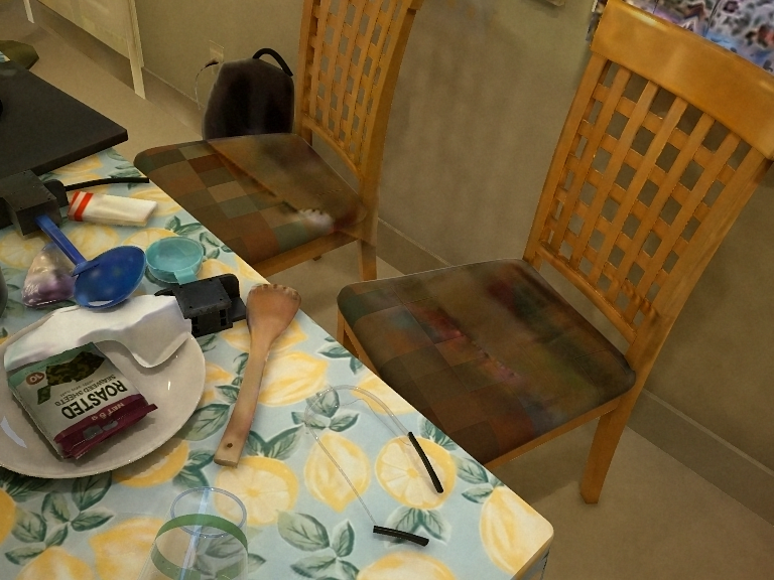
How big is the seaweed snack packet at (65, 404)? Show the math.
Actual span ≈ 8.8 cm
Opposite edges: (36, 424), (118, 369)
Span in the image = √((118 − 36)² + (424 − 369)²) = 99 px
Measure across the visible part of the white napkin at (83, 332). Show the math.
Actual span ≈ 16.8 cm
Opposite edges: (25, 334), (191, 330)
Span in the image = √((191 − 25)² + (334 − 330)²) = 166 px
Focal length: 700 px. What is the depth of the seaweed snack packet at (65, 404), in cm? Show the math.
Distance from the camera = focal length × actual span / span in the image = 700 × 8.8 / 99 = 62.2 cm
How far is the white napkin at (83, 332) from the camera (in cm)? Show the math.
Distance from the camera = focal length × actual span / span in the image = 700 × 16.8 / 166 = 70.8 cm
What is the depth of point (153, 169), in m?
1.572
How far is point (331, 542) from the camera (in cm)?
61.5
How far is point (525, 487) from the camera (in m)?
1.558
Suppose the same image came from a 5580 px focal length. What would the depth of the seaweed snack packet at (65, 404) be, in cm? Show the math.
Distance from the camera = focal length × actual span / span in the image = 5580 × 8.8 / 99 = 496.0 cm
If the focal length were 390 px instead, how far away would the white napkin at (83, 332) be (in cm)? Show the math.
Distance from the camera = focal length × actual span / span in the image = 390 × 16.8 / 166 = 39.5 cm
